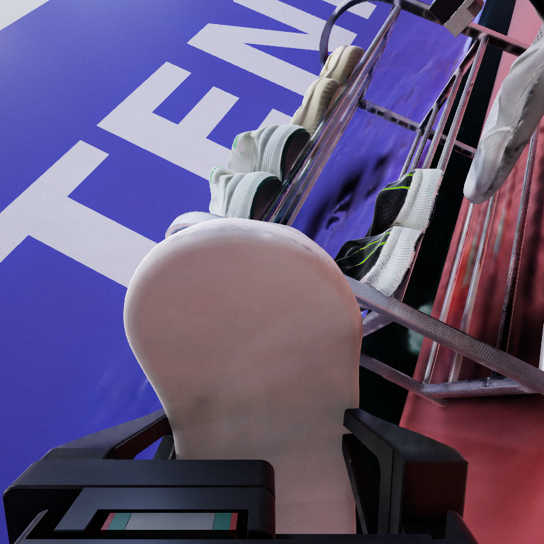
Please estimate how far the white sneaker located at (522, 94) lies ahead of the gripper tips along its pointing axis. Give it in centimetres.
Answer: Measured along the approach axis, the fingertips are short of the white sneaker located at (522, 94) by 21.4 cm.
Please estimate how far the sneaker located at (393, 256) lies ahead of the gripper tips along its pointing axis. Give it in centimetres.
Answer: Measured along the approach axis, the fingertips are short of the sneaker located at (393, 256) by 15.2 cm.
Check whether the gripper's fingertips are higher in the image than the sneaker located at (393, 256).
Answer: No.
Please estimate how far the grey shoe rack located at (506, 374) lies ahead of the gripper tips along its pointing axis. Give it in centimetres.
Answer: Measured along the approach axis, the fingertips are short of the grey shoe rack located at (506, 374) by 13.8 cm.
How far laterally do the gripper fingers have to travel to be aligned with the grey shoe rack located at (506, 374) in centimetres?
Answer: The side offset from the fingertips to the grey shoe rack located at (506, 374) works out to 23.8 cm to the right.
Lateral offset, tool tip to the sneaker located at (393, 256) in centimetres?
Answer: Laterally, the sneaker located at (393, 256) lies away from the gripper tips by 12.4 cm to the right.
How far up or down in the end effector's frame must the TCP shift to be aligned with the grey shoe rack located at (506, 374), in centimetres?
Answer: The up/down move of the end effector in its own frame that lines it up with the grey shoe rack located at (506, 374) is 4.8 cm down.
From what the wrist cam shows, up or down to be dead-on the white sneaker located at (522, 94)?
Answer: Pointing the TCP at the white sneaker located at (522, 94) means moving it in the image up.
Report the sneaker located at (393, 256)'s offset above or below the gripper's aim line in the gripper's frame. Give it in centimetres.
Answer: According to the wrist camera, the sneaker located at (393, 256) sits relative to the claw's center line at 6.8 cm up.
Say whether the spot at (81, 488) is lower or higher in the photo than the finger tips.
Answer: In the photo, the spot at (81, 488) appears lower than the finger tips.
